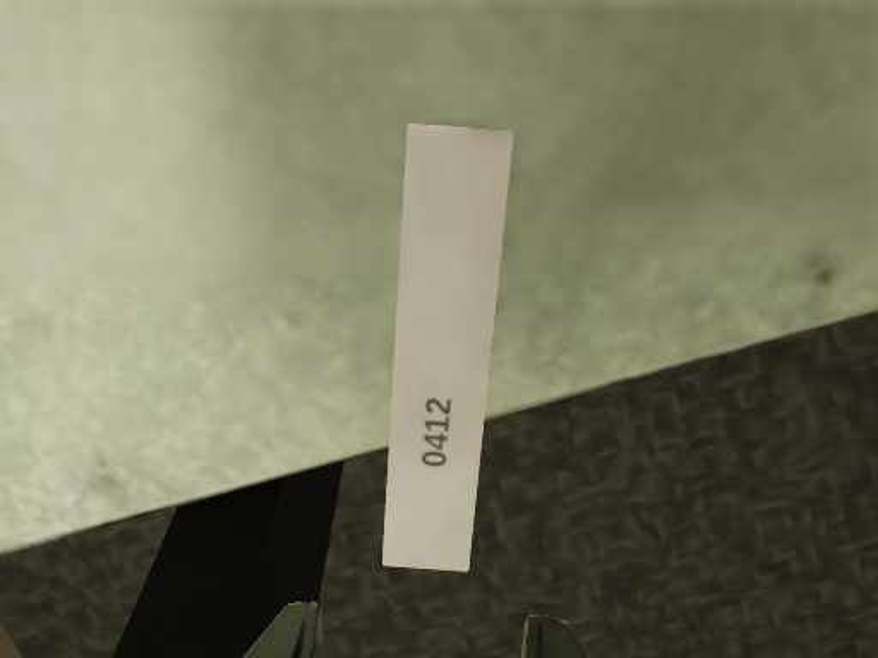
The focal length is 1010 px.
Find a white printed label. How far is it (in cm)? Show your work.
Pixel: (432, 506)
Edges: (394, 344), (491, 351)
Apparent size = √((491 − 394)² + (351 − 344)²) = 97 px
Real size ≈ 1.2 cm
Depth = focal length × real size ÷ apparent size = 1010 × 1.2 ÷ 97 = 12.5 cm
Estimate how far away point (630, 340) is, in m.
0.125
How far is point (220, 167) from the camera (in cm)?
11.6
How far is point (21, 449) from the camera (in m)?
0.133
